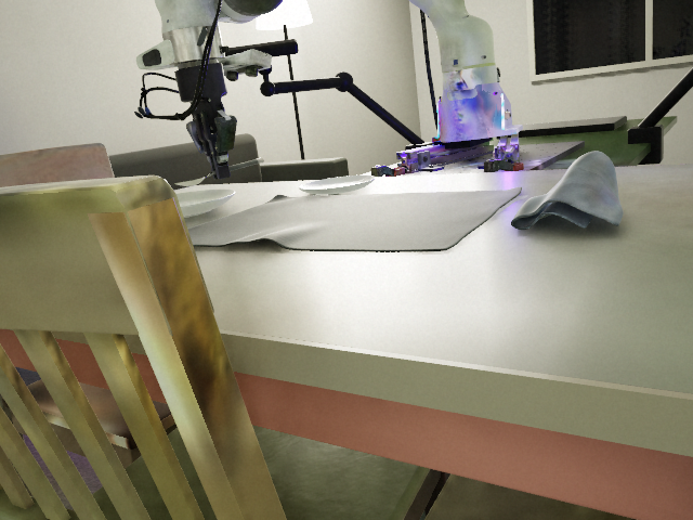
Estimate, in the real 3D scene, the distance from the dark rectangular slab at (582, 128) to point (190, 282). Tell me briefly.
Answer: 66.6in or so.
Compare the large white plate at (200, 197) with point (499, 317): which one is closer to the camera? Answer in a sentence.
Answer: Point (499, 317) is the nearer one.
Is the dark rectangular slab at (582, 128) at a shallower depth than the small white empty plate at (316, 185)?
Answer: nope
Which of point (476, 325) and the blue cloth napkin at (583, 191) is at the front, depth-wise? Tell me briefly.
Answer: Closer: point (476, 325)
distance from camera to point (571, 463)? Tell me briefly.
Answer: Estimated at 14.5in.
